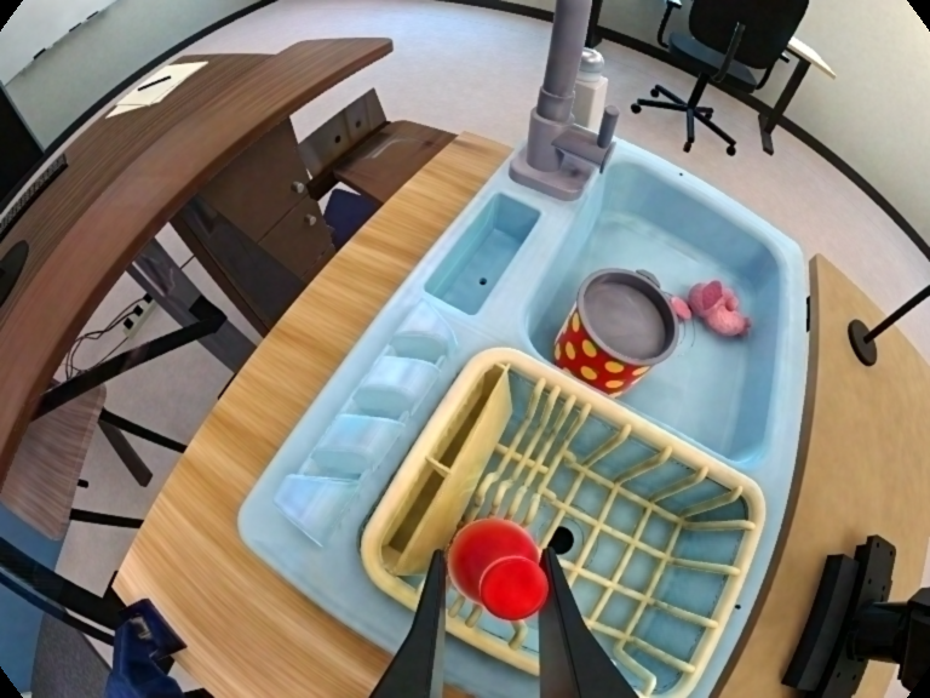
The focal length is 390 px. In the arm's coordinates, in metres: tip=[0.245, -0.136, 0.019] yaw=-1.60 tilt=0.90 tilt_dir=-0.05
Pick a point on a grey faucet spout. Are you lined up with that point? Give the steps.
Grey faucet spout: at (564, 43)
Spot straight below the gripper: (477, 543)
Offset right in the picture ≈ 0.044 m
Offset up in the picture ≈ 0.232 m
Picture right, in the arm's axes = (cos(yaw), sin(yaw)) = (cos(-1.60), sin(-1.60)) = (-0.029, -1.000)
Picture up, in the arm's axes = (-sin(yaw), cos(yaw)) = (1.000, -0.029)
Move = offset right × picture right + offset up × picture up = 0.044 × (-0.029, -1.000) + 0.232 × (1.000, -0.029) = (0.231, -0.051) m
New position = tip + move = (0.245, -0.136) + (0.231, -0.051) = (0.476, -0.187) m
Distance to move = √(0.231² + (-0.051)²) = 0.237 m
Lined up (within 0.02 m)? 0.237 ≥ 0.02, so no
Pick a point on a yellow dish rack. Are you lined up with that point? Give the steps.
Yellow dish rack: at (413, 511)
Spot straight below the gripper: (477, 543)
Offset right in the picture ≈ -0.034 m
Offset up in the picture ≈ 0.017 m
Picture right, in the arm's axes = (cos(yaw), sin(yaw)) = (cos(-1.60), sin(-1.60)) = (-0.029, -1.000)
Picture up, in the arm's axes = (-sin(yaw), cos(yaw)) = (1.000, -0.029)
Move = offset right × picture right + offset up × picture up = -0.034 × (-0.029, -1.000) + 0.017 × (1.000, -0.029) = (0.018, 0.034) m
New position = tip + move = (0.245, -0.136) + (0.018, 0.034) = (0.263, -0.102) m
Distance to move = √(0.018² + 0.034²) = 0.038 m
Lined up (within 0.02 m)? 0.038 ≥ 0.02, so no
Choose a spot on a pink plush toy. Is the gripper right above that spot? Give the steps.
Pink plush toy: at (707, 297)
Spot straight below the gripper: (477, 543)
Offset right in the picture ≈ 0.177 m
Offset up in the picture ≈ 0.155 m
Picture right, in the arm's axes = (cos(yaw), sin(yaw)) = (cos(-1.60), sin(-1.60)) = (-0.029, -1.000)
Picture up, in the arm's axes = (-sin(yaw), cos(yaw)) = (1.000, -0.029)
Move = offset right × picture right + offset up × picture up = 0.177 × (-0.029, -1.000) + 0.155 × (1.000, -0.029) = (0.150, -0.181) m
New position = tip + move = (0.245, -0.136) + (0.150, -0.181) = (0.395, -0.317) m
Distance to move = √(0.150² + (-0.181)²) = 0.235 m
Lined up (within 0.02 m)? 0.235 ≥ 0.02, so no
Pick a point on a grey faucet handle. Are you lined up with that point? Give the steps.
Grey faucet handle: at (606, 133)
Spot straight below the gripper: (477, 543)
Offset right in the picture ≈ 0.074 m
Offset up in the picture ≈ 0.209 m
Picture right, in the arm's axes = (cos(yaw), sin(yaw)) = (cos(-1.60), sin(-1.60)) = (-0.029, -1.000)
Picture up, in the arm's axes = (-sin(yaw), cos(yaw)) = (1.000, -0.029)
Move = offset right × picture right + offset up × picture up = 0.074 × (-0.029, -1.000) + 0.209 × (1.000, -0.029) = (0.207, -0.080) m
New position = tip + move = (0.245, -0.136) + (0.207, -0.080) = (0.452, -0.216) m
Distance to move = √(0.207² + (-0.080)²) = 0.222 m
Lined up (within 0.02 m)? 0.222 ≥ 0.02, so no
